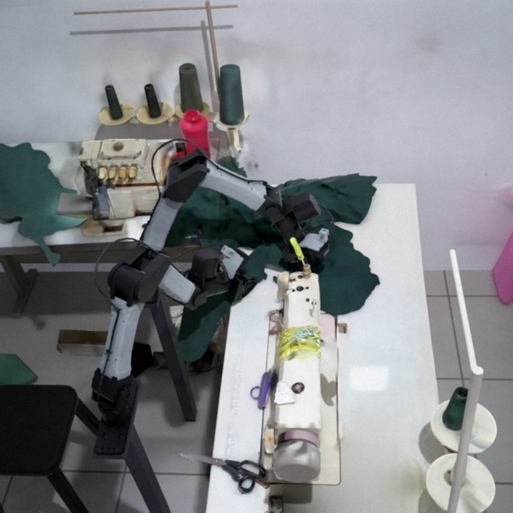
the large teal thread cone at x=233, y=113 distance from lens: 2.16 meters
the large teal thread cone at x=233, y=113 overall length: 0.19 meters
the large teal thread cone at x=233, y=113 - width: 0.07 meters
